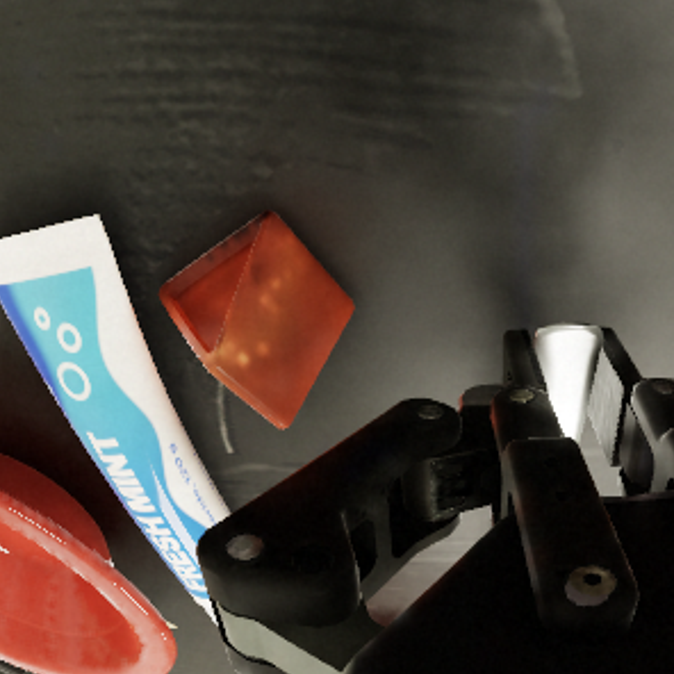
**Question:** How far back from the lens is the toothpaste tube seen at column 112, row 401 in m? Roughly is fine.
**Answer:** About 0.19m

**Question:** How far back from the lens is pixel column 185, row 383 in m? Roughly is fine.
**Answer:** About 0.22m

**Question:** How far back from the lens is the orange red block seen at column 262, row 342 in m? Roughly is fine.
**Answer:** About 0.16m

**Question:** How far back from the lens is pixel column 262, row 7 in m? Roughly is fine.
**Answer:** About 0.14m

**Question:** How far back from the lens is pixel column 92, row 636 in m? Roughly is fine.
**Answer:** About 0.29m

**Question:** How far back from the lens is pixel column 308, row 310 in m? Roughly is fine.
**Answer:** About 0.17m

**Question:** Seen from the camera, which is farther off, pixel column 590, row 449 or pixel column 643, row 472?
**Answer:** Pixel column 590, row 449

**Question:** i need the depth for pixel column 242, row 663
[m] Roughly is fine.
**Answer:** About 0.09m

